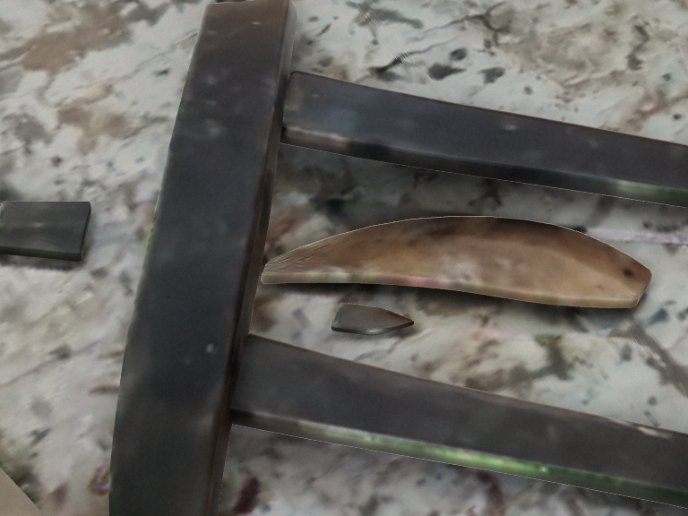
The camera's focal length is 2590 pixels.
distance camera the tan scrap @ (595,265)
1.34 metres
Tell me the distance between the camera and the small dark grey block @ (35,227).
1.36 metres
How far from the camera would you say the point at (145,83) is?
1.42 metres
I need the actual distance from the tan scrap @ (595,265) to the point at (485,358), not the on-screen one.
0.08 metres
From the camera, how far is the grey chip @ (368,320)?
1.33 metres
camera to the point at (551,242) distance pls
1.35 metres
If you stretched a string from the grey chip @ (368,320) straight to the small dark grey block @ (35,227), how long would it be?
0.18 metres
